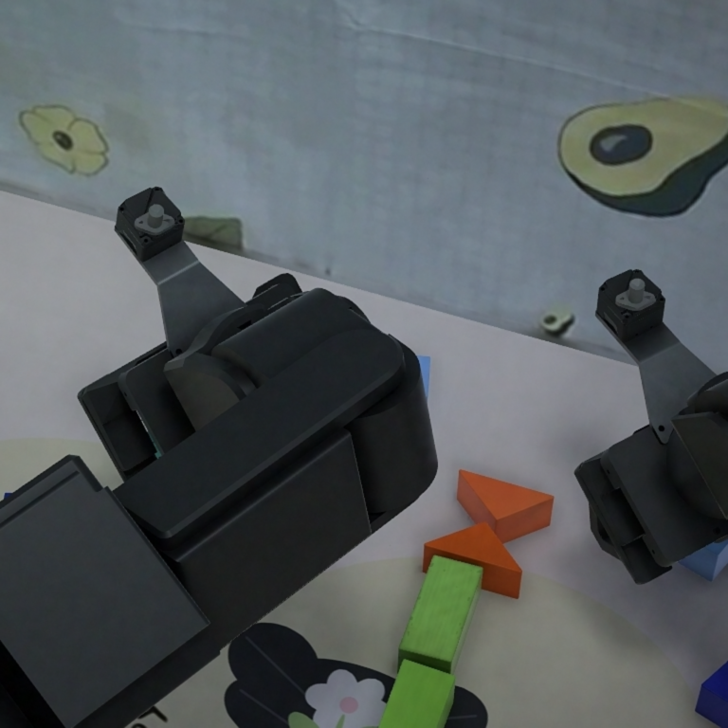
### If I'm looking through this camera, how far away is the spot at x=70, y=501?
Close to 98.2 cm.

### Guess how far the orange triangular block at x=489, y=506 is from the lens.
The camera is 127.6 cm from the orange triangular block at x=489, y=506.

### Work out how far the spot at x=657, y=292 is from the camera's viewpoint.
Roughly 119.0 cm from the viewpoint.

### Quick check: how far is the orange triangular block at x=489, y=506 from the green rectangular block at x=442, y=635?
About 8.4 cm.

